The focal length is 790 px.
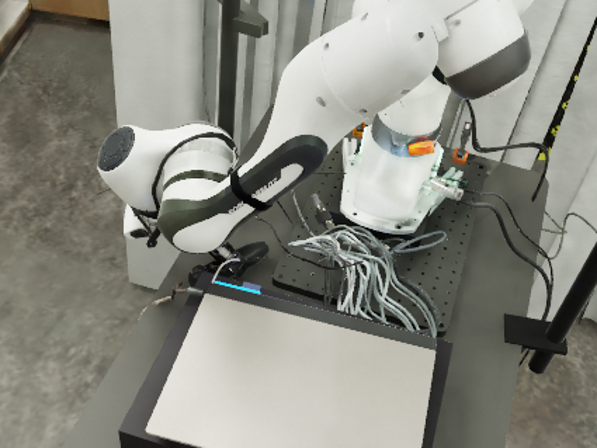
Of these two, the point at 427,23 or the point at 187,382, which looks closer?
the point at 427,23

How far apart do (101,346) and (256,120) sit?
814 mm

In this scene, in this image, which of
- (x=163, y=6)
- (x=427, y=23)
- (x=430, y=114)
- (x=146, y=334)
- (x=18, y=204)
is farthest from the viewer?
(x=18, y=204)

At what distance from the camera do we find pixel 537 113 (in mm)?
1933

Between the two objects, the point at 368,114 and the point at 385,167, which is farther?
the point at 385,167

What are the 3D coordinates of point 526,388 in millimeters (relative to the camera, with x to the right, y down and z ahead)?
(665, 480, 2272)

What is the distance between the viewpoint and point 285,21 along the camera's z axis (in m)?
1.777

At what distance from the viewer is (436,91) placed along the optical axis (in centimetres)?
128.7

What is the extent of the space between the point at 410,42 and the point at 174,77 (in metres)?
1.084

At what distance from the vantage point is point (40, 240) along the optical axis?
2.479 m

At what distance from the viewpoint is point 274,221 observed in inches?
56.87

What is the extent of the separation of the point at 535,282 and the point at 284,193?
1.460 metres

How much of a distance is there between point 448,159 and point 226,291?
25.50 inches

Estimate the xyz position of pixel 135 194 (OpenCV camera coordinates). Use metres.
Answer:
(-0.220, -0.039, 1.070)

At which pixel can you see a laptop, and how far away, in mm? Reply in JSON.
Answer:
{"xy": [333, 370], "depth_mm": 1058}

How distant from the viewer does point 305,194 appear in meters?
1.503

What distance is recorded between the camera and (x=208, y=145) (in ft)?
3.420

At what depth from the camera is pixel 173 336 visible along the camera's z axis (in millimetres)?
1128
